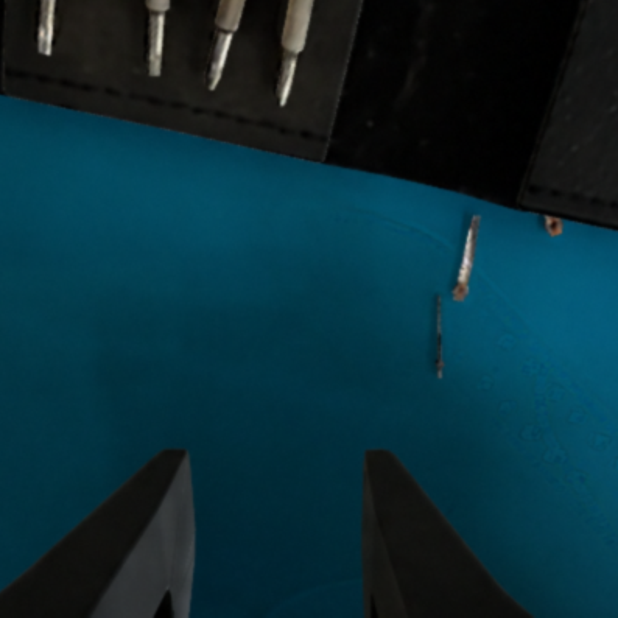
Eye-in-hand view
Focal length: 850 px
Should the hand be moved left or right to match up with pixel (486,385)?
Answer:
right
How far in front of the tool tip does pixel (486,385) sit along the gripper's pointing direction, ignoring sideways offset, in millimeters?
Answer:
42 mm
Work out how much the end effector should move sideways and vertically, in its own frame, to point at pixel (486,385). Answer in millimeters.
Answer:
right: 32 mm; down: 15 mm
